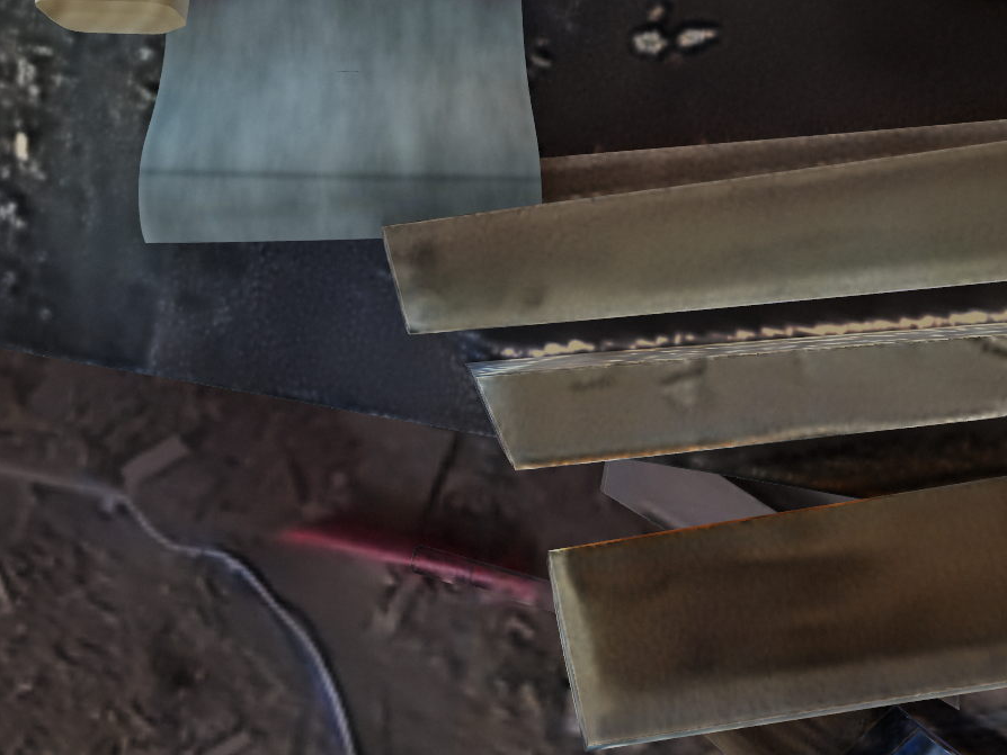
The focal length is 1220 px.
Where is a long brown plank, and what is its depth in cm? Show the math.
Pixel: (751, 601)
Edge pixels: (775, 513), (808, 717)
Apparent span = √((808 − 775)² + (717 − 513)²) = 207 px
Real span ≈ 5.0 cm
Distance = focal length × real span / apparent span = 1220 × 5.0 / 207 = 29.5 cm
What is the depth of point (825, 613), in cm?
29.6
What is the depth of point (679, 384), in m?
0.290
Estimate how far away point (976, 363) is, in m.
0.293
